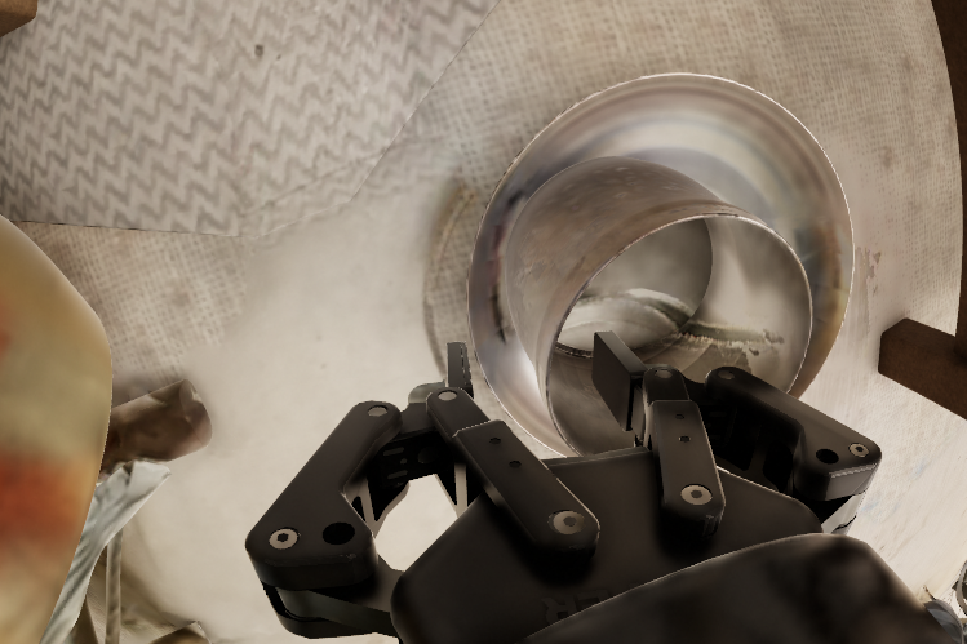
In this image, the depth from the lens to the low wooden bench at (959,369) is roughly 201 mm.
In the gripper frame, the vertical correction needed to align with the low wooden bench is 46 mm down.
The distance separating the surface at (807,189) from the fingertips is 217 mm.
